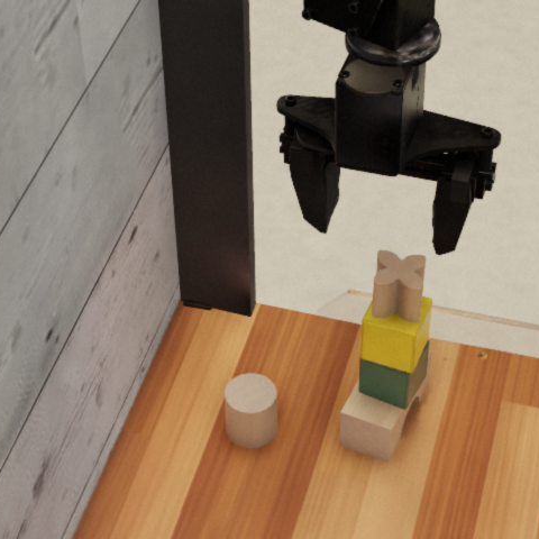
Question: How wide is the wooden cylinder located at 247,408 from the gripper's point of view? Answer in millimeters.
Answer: about 28 mm

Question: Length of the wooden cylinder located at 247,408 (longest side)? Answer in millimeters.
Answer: about 41 mm

